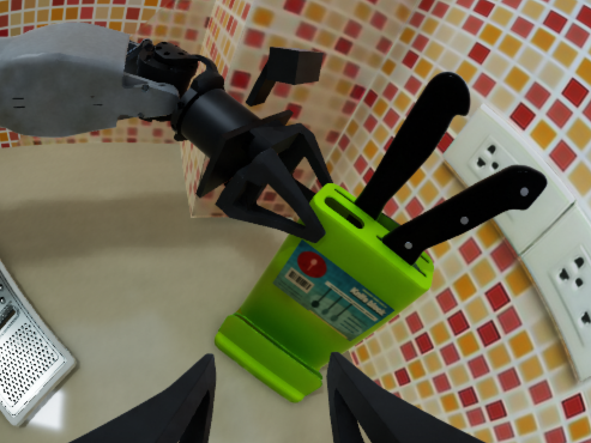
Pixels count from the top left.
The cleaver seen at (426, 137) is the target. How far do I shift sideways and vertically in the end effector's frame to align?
The sideways and vertical offset from the gripper's axis to the cleaver seen at (426, 137) is 4 in right and 4 in up.
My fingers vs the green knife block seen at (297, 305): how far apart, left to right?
Roughly 1 in right for the green knife block seen at (297, 305).
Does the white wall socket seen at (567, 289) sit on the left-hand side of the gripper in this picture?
No.
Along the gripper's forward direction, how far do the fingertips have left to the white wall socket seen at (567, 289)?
1 in from the fingertips.
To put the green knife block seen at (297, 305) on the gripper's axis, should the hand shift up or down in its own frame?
In the gripper frame, pointing straight at the green knife block seen at (297, 305) requires the gripper to move down.
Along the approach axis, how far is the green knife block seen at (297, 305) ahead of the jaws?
Close to 6 in.
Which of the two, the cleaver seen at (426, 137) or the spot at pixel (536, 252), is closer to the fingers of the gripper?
Go with the cleaver seen at (426, 137).
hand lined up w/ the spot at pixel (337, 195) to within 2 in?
No.
